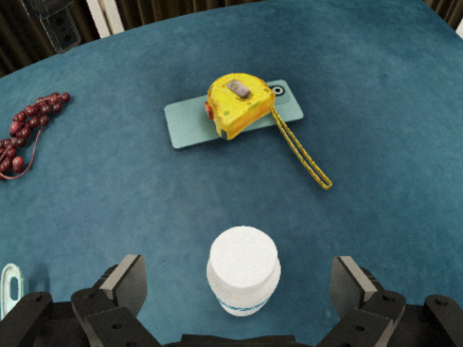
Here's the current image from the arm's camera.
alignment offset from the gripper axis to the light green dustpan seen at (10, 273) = 9 inches left, 3 inches down
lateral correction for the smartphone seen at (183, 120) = left
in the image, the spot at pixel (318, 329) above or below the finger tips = below
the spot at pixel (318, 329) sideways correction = 3 inches right
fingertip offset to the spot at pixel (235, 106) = 0 inches left, 4 inches up, 9 inches forward
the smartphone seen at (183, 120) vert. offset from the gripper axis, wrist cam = 3 inches up
